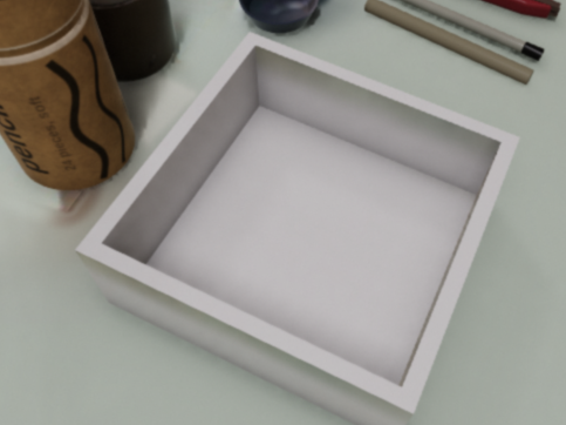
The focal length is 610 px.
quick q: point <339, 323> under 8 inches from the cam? No.
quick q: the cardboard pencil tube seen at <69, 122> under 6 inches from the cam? No.
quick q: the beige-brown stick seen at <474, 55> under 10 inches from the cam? No.
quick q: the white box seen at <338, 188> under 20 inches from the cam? Yes.
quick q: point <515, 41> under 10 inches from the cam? No.
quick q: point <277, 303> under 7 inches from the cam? No.
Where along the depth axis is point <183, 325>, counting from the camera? 11.8 inches from the camera.
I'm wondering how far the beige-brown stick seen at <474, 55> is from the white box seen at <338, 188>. Roughly 5.9 inches in a straight line.
